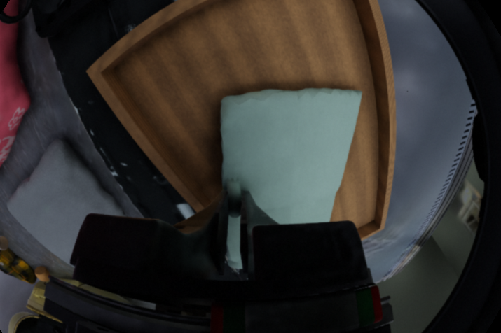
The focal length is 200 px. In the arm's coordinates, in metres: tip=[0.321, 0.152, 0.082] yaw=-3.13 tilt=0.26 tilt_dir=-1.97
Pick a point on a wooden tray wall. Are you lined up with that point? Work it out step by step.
Wooden tray wall: at (149, 28)
Spot straight below the gripper: (231, 173)
Offset right in the picture ≈ -0.043 m
Offset up in the picture ≈ 0.110 m
Picture right, in the arm's axes = (cos(yaw), sin(yaw)) = (cos(-3.13), sin(-3.13)) = (-1.000, -0.012)
Picture up, in the arm's axes = (-sin(yaw), cos(yaw)) = (0.012, -1.000)
Move = offset right * picture right + offset up * picture up = -0.043 * (-1.000, -0.012) + 0.110 * (0.012, -1.000) = (0.044, -0.109) m
New position = tip + move = (0.321, 0.152) + (0.044, -0.109) = (0.365, 0.043) m
Length of the move = sqrt(0.044^2 + (-0.109)^2) = 0.118 m
Lined up (within 0.02 m)? 0.118 >= 0.02, so no
